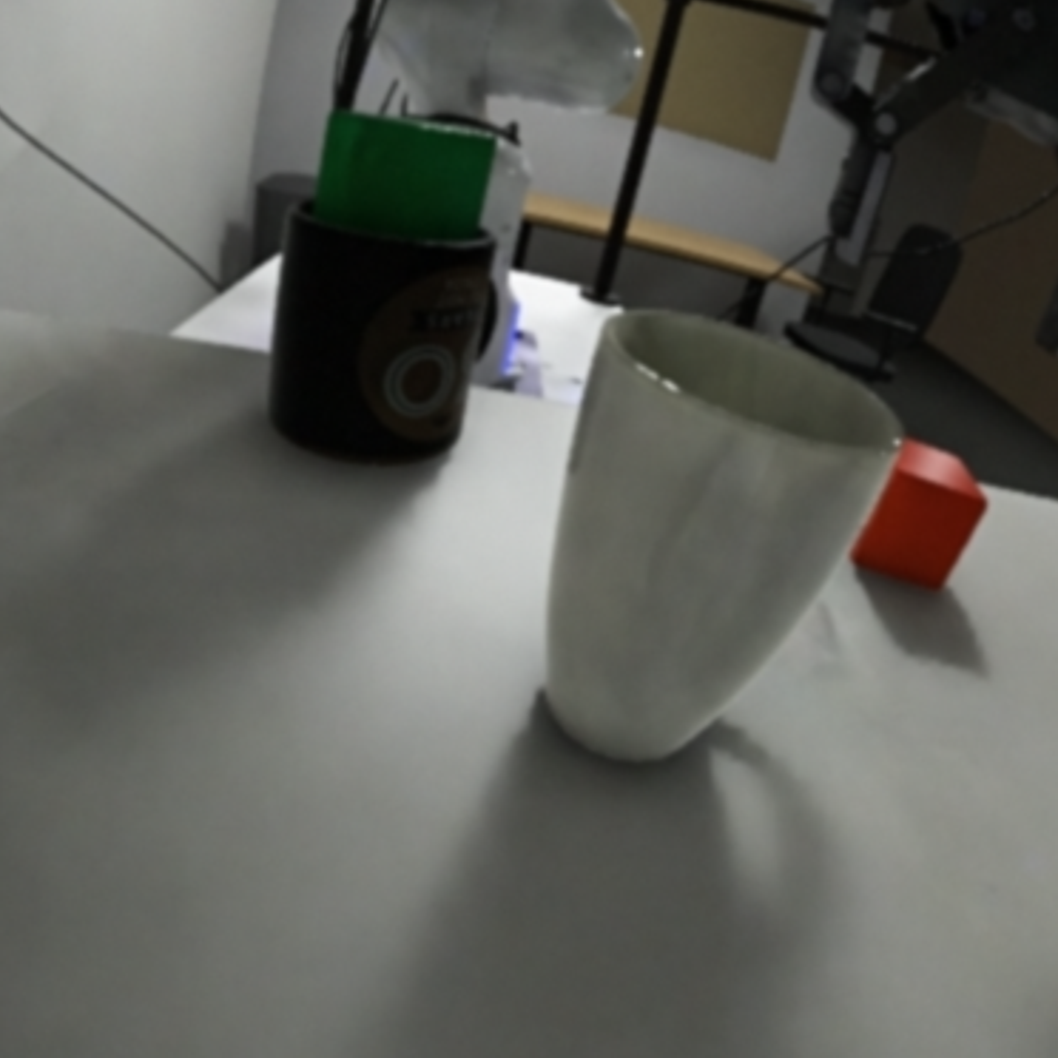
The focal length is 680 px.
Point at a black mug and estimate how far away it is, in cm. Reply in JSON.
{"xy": [354, 371], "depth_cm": 24.8}
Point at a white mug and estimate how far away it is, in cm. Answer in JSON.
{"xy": [769, 465], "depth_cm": 11.1}
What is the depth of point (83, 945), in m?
0.09
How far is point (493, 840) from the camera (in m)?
0.14
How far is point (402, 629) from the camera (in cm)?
19.3
